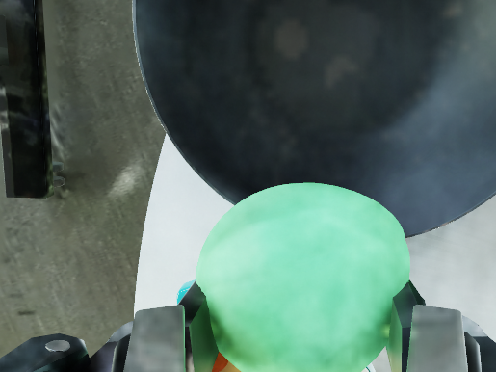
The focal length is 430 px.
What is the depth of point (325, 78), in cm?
22.3
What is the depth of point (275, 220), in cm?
10.9
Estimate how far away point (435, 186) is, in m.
0.198
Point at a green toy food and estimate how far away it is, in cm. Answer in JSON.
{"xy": [296, 282], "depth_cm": 10.3}
